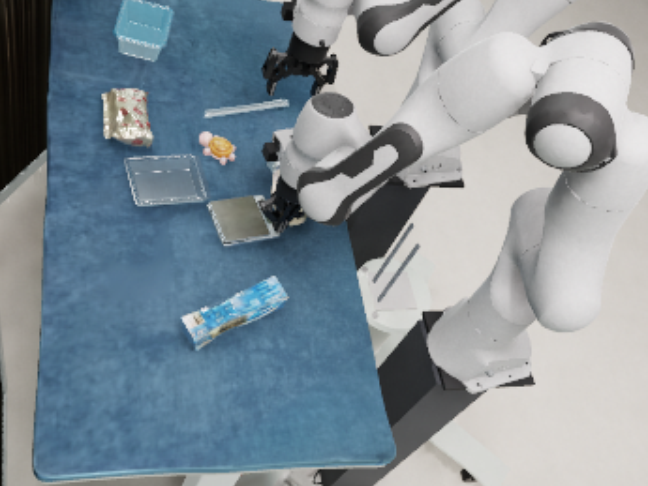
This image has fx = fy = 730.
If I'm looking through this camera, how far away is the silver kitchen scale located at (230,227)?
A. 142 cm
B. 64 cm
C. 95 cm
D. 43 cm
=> A
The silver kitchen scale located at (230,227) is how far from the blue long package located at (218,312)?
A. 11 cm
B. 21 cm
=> B
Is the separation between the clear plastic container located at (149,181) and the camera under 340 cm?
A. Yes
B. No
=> A
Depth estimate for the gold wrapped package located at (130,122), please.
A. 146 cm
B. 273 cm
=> A
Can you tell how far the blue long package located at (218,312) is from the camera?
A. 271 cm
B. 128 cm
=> B
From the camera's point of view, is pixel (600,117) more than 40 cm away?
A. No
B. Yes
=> B
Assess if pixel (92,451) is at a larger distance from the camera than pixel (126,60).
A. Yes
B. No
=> B
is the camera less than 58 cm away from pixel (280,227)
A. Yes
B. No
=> B
